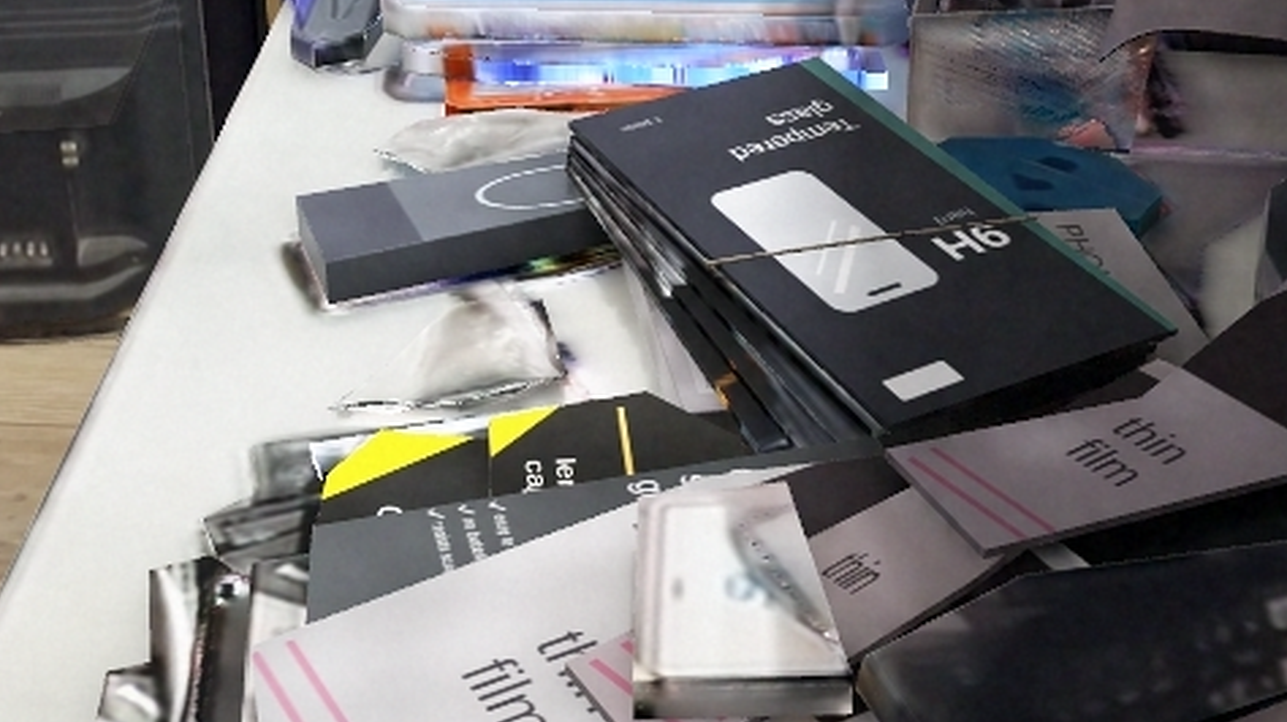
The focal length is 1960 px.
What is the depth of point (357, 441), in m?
0.55
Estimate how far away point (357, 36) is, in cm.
77.5
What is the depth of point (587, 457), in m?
0.53
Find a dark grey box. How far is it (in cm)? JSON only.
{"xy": [408, 232], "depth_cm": 63.3}
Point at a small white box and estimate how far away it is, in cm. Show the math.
Pixel: (737, 549)
Opposite edges: (635, 603), (825, 598)
Size in pixels = √((825 − 635)² + (603 − 598)²) = 190 px
Actual size ≈ 4.1 cm
Depth = focal length × actual size ÷ size in pixels = 1960 × 4.1 ÷ 190 = 42.3 cm
